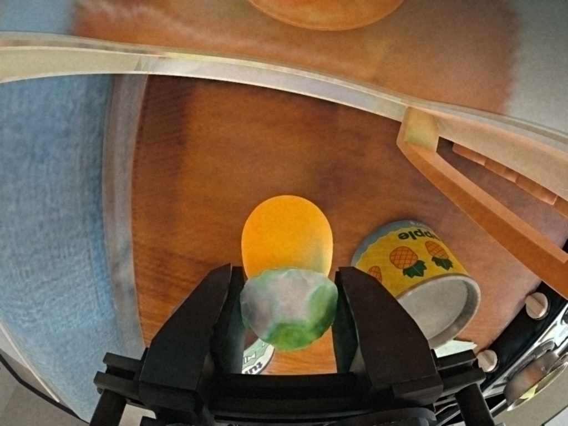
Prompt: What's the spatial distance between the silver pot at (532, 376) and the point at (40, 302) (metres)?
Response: 0.477 m

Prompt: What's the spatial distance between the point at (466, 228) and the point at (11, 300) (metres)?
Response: 0.314 m

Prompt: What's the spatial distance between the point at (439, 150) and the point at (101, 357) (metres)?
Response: 0.358 m

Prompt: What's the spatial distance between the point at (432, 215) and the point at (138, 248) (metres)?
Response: 0.198 m

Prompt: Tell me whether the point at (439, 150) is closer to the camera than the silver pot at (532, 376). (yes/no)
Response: yes

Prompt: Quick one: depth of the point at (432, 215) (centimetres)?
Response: 15.2 cm

